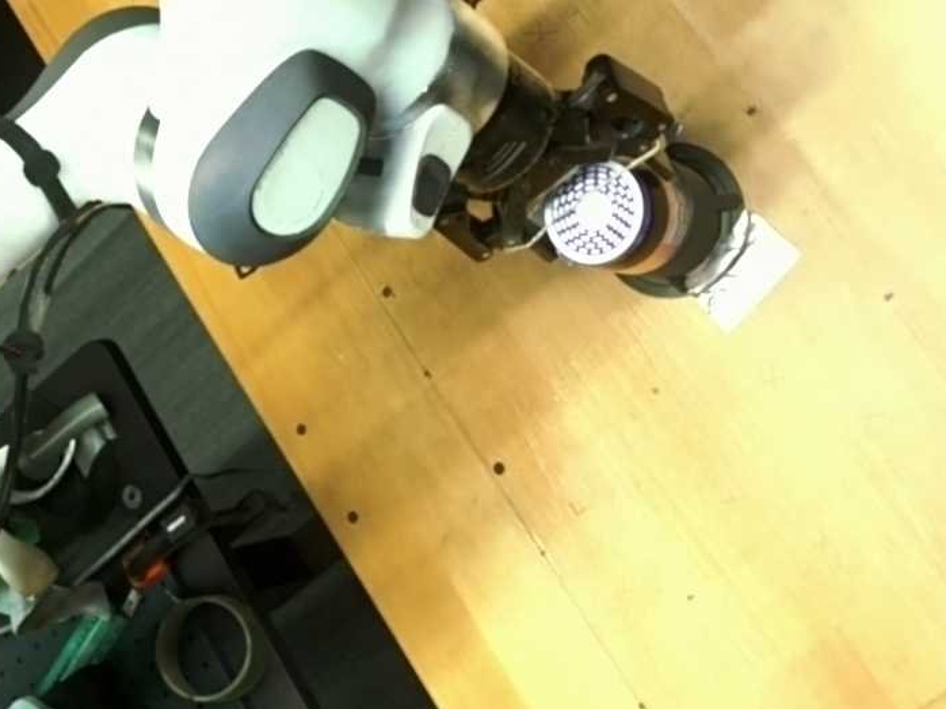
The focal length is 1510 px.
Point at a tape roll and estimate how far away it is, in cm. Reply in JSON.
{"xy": [252, 671], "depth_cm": 120.2}
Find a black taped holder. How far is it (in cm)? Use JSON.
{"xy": [725, 233], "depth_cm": 100.2}
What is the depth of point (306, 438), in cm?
117.0
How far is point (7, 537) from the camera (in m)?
1.13
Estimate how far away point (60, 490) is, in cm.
130.9
